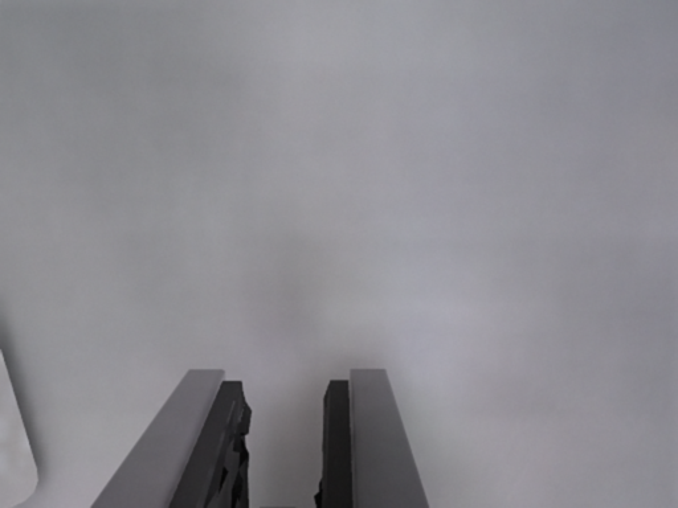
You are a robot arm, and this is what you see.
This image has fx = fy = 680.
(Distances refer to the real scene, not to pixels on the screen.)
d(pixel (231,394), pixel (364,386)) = 1.3 centimeters.
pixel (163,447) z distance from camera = 5.6 centimeters.
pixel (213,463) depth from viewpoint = 5.6 centimeters.
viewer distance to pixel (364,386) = 6.8 centimeters.
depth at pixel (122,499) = 4.8 centimeters.
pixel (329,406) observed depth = 6.5 centimeters.
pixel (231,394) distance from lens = 6.8 centimeters.
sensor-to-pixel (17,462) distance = 11.3 centimeters.
